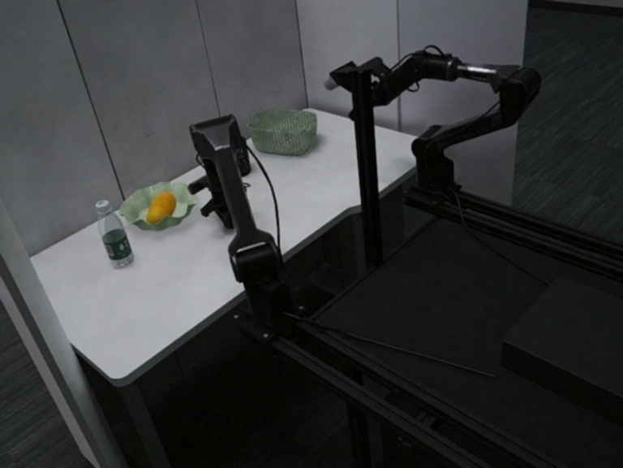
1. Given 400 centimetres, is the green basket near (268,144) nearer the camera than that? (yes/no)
yes
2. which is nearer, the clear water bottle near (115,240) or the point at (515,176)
the clear water bottle near (115,240)
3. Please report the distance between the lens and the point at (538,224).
approx. 149 centimetres
